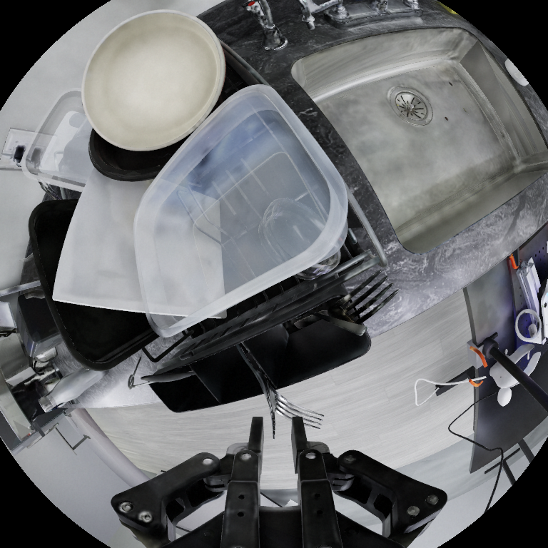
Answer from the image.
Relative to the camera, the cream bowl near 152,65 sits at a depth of 141 mm.
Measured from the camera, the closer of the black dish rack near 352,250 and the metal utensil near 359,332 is the metal utensil.
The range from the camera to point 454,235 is 256 mm.
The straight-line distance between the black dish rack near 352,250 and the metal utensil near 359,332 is 176 mm.
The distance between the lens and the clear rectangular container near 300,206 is 160 mm.
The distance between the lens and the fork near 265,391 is 173 mm.
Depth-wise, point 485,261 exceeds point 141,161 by 46 mm.
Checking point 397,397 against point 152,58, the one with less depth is point 152,58.
